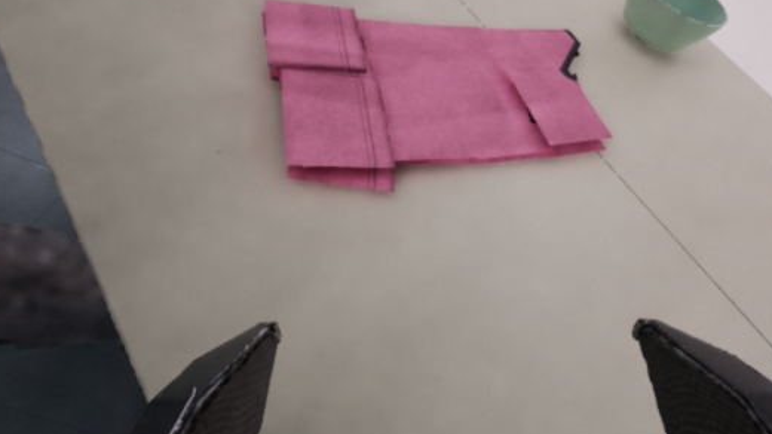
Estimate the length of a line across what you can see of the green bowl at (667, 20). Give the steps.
Actual span ≈ 12.9 cm
Edge pixels: (623, 16), (727, 16)
Span in pixels = 727 − 623 = 104 px
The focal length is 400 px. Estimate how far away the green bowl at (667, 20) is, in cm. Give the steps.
Distance = focal length × actual span ÷ span in pixels = 400 × 12.9 ÷ 104 = 49.6 cm
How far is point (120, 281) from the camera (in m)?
0.215
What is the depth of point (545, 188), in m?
0.349
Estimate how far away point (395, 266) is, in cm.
26.9
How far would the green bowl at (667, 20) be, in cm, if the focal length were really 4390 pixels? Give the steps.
Distance = focal length × actual span ÷ span in pixels = 4390 × 12.9 ÷ 104 = 544.5 cm
